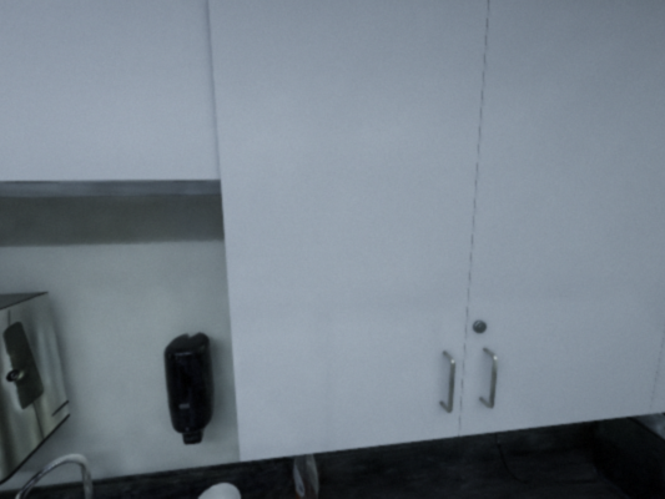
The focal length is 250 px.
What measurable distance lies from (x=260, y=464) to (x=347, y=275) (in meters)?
0.786

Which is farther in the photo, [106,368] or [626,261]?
[106,368]

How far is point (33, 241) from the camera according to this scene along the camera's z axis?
0.597m

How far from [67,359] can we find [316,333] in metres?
0.774

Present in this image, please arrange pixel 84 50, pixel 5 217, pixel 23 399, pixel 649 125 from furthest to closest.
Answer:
1. pixel 5 217
2. pixel 23 399
3. pixel 649 125
4. pixel 84 50

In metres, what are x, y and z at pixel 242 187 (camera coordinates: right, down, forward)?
(-0.140, -0.094, 0.377)

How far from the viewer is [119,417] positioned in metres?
0.703

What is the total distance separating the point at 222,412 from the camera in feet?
2.508

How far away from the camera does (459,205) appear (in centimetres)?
45.1

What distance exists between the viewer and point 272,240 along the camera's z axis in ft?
1.301

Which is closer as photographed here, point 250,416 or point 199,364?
point 250,416

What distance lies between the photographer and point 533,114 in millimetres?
453

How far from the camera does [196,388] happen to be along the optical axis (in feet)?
2.054

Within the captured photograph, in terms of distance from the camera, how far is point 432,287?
463 millimetres

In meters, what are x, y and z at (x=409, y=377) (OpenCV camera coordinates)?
(0.136, 0.233, 0.480)

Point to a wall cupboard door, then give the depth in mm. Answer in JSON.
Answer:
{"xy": [368, 95], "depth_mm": 395}

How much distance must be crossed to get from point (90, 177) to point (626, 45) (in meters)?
0.877

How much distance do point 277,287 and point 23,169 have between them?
39.9cm
